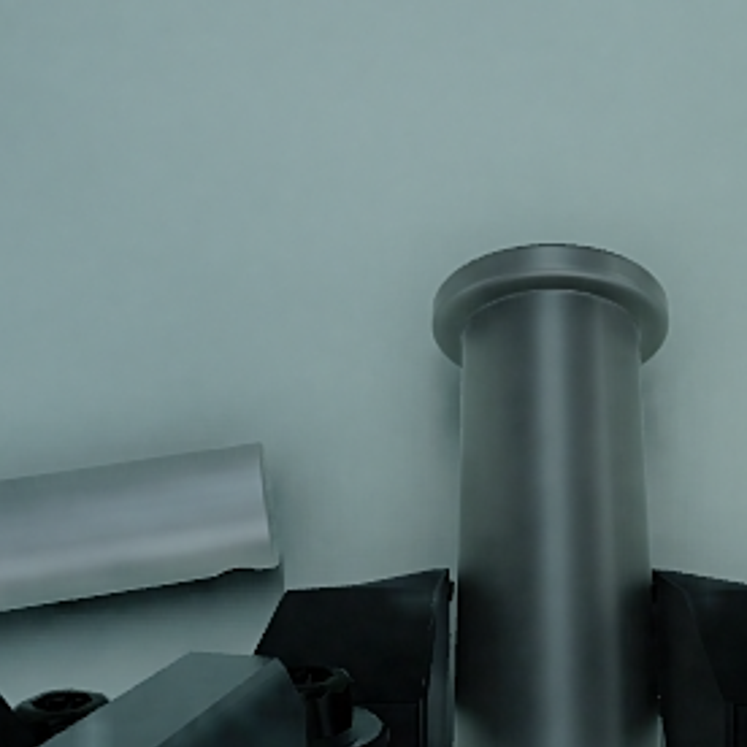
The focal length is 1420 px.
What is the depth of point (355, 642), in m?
0.100
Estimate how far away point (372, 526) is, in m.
0.160
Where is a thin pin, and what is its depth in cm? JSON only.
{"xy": [55, 529], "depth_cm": 14.4}
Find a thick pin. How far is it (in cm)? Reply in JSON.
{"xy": [518, 594], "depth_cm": 13.3}
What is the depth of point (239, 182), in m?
0.188
